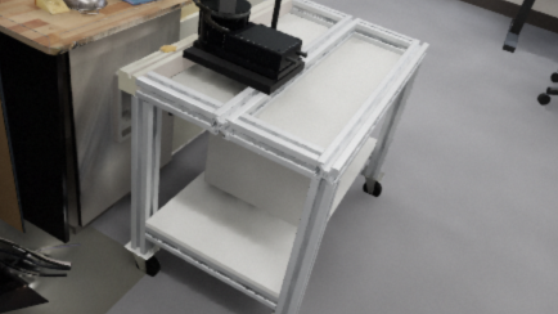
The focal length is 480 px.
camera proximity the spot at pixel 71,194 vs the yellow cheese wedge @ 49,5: the yellow cheese wedge @ 49,5
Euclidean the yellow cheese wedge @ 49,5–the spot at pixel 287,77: 0.469 m
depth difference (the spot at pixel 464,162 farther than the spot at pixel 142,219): 0.691 m
